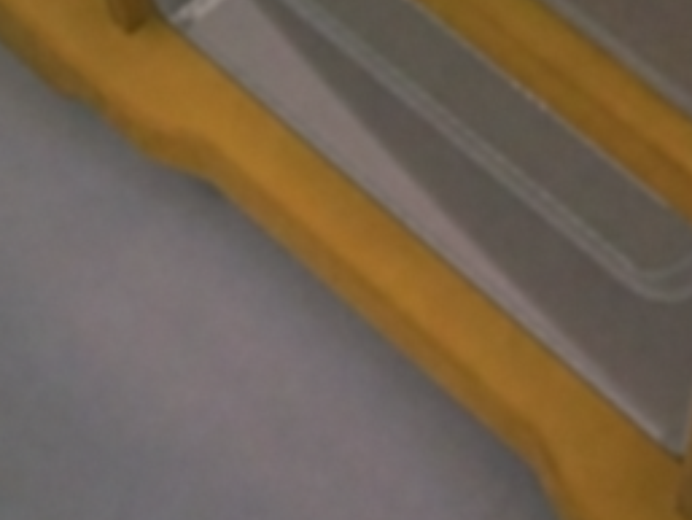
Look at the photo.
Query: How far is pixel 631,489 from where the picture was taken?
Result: Roughly 281 mm.
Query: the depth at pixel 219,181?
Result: Roughly 320 mm.
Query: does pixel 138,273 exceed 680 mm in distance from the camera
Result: No.
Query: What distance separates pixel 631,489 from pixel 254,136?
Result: Roughly 82 mm.
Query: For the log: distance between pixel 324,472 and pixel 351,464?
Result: Roughly 4 mm.
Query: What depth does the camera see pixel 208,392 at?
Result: Roughly 319 mm.
